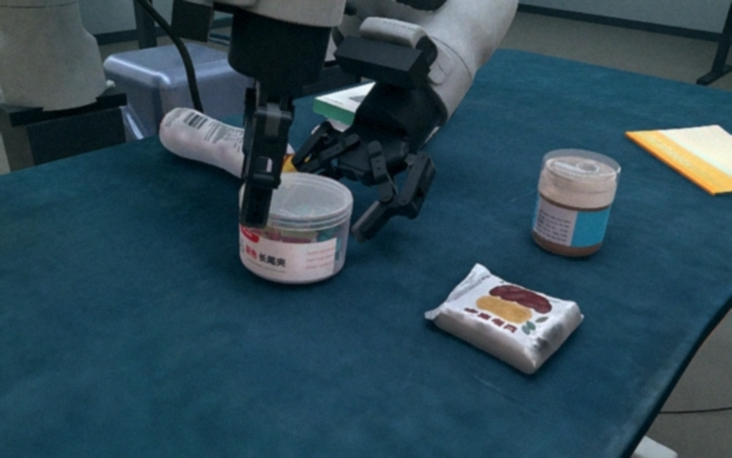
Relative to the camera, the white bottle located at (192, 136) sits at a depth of 750 mm.
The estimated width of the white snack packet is 101 mm.
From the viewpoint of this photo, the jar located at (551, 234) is 608 mm away.
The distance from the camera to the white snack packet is 487 mm.
